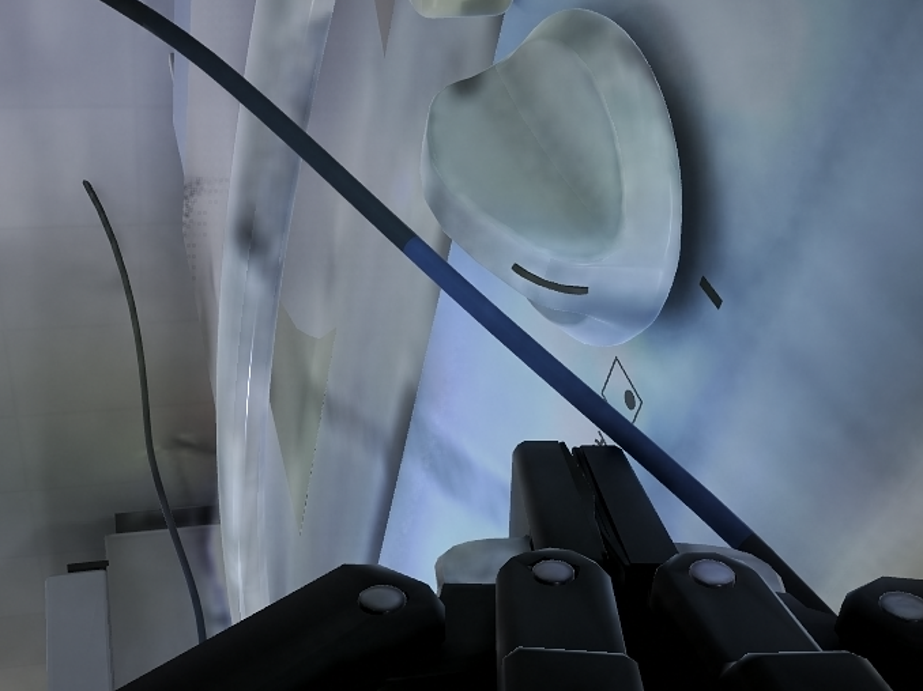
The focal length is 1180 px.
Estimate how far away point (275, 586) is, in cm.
60.5
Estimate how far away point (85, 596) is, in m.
1.533
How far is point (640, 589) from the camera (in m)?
0.132
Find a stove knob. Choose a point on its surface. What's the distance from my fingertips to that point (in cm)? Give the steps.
Where the fingertips would meet: pixel (565, 507), depth ≈ 17.0 cm
Stove knob: pixel (594, 151), depth ≈ 18.0 cm
Ahead = object depth - fingertip depth = 18.0 - 17.0 = 1.0 cm
Right of the fingertips ≈ 0.6 cm
Down from the fingertips ≈ -5.3 cm
Total distance = √(ahead² + right² + down²) = √(1.0² + 0.6² + (-5.3)²) = 5.4 cm
